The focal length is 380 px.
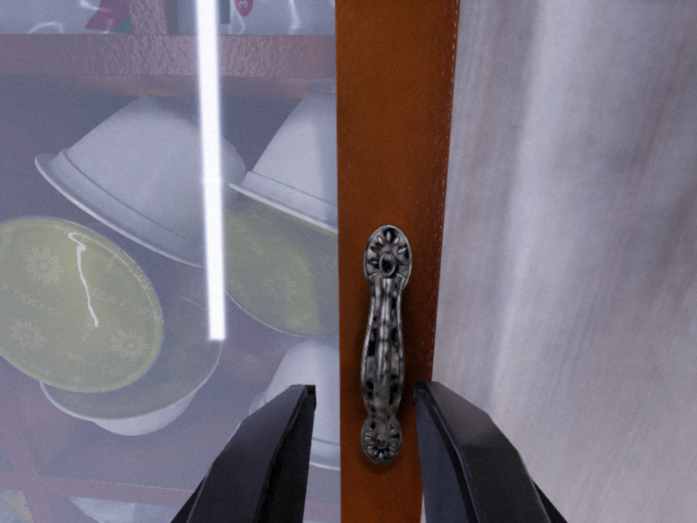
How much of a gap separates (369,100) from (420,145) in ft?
0.042

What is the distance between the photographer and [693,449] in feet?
0.492

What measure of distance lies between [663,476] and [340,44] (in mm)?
210

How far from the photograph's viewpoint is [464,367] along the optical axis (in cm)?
15.3

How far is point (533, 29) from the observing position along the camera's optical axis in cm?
11.4

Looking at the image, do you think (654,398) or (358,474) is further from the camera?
(654,398)

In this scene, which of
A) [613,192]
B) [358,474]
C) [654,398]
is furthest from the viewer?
[654,398]

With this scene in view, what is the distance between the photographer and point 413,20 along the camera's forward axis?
6.6 cm

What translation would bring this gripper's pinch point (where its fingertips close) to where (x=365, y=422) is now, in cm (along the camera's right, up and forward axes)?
(0.0, -1.3, 1.5)

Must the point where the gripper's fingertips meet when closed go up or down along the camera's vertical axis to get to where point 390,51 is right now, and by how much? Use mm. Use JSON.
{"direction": "up", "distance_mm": 65}

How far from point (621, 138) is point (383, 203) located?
0.318 feet

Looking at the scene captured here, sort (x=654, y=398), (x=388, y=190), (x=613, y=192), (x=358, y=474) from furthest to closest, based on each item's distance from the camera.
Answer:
(x=654, y=398), (x=613, y=192), (x=358, y=474), (x=388, y=190)

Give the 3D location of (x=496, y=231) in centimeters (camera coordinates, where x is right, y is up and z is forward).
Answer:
(5.4, 1.1, 13.4)

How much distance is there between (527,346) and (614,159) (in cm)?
7.4

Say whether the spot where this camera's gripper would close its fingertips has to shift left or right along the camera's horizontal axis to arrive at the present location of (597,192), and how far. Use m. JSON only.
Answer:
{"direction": "right", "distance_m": 0.081}

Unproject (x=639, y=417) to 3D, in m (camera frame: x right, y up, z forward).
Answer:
(0.120, -0.064, 0.149)

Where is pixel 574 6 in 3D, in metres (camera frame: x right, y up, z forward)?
(0.068, 0.077, 0.110)

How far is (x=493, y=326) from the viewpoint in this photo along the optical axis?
0.146 m

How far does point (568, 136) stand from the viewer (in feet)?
0.398

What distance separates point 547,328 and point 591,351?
20mm

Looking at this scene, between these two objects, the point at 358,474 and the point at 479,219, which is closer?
the point at 358,474

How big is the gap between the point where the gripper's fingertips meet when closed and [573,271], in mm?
99

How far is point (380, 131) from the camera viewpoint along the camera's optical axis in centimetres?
7.3

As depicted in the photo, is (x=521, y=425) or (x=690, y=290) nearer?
(x=690, y=290)

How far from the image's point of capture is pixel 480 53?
0.118 m

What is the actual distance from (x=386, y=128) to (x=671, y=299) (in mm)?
133

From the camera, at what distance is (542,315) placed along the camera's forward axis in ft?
0.464
